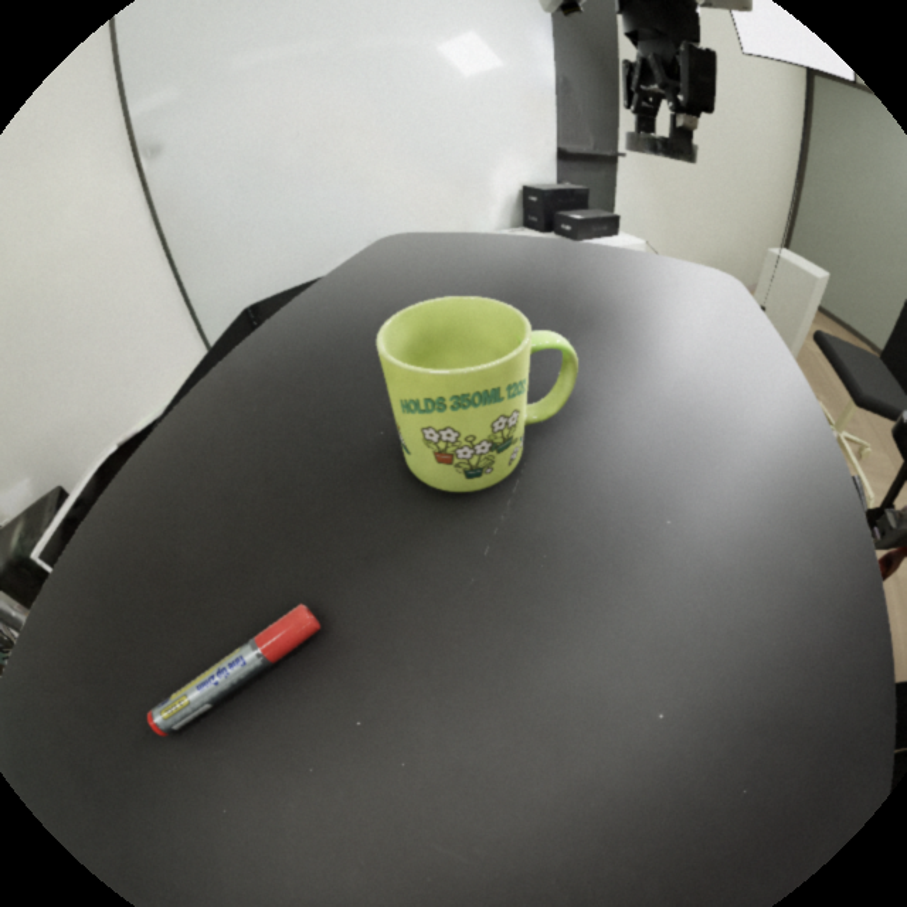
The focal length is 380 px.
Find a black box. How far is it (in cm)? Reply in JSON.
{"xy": [605, 223], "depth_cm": 95.6}
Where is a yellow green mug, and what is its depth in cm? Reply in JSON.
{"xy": [445, 418], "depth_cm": 19.6}
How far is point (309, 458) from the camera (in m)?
0.28
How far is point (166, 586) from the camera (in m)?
0.20
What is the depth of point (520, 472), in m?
0.25
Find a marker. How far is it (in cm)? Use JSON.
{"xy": [247, 661], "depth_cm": 15.9}
